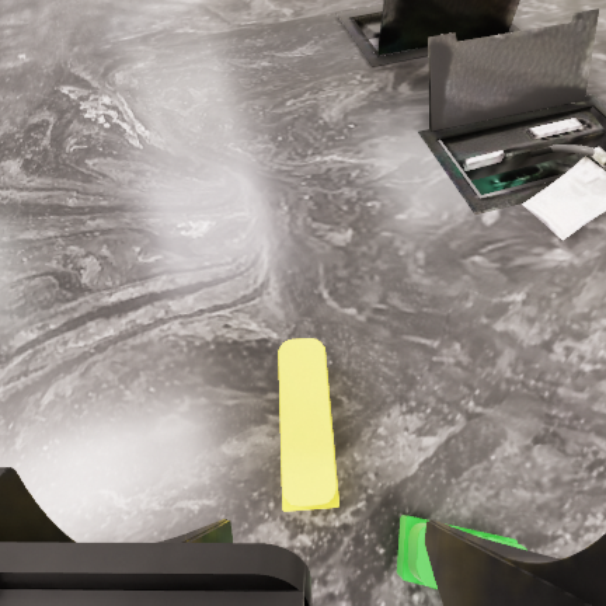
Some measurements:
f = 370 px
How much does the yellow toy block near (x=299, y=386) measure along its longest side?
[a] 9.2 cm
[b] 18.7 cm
a
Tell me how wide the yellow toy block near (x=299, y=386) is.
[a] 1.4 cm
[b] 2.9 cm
b
